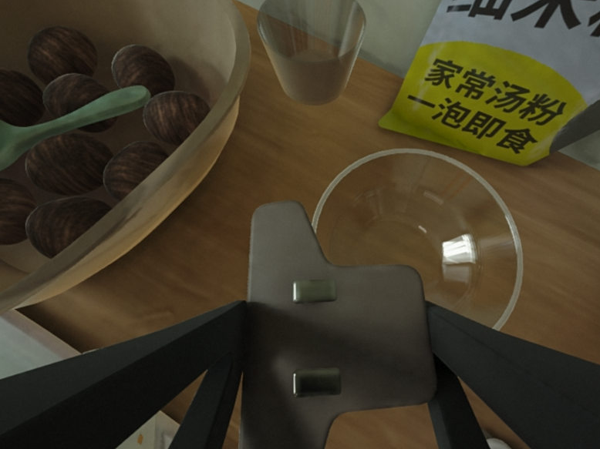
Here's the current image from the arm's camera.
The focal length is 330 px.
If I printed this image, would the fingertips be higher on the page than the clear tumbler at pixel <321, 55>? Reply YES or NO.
NO.
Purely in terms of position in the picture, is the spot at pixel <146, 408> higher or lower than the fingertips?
The spot at pixel <146, 408> is lower in the picture.
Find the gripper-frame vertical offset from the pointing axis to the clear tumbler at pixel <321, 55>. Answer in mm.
Move 112 mm up.
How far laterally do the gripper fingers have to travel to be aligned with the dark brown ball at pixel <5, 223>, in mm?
It's 205 mm left.
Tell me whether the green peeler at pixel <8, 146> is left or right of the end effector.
Looks like left.
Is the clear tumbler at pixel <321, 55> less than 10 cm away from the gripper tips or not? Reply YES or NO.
NO
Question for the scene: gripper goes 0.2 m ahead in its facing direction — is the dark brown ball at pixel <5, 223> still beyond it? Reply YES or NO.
NO
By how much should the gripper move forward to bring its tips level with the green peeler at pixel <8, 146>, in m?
About 0.132 m, forward only.
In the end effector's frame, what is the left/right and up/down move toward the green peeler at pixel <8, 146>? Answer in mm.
Shift 215 mm left and 39 mm up.
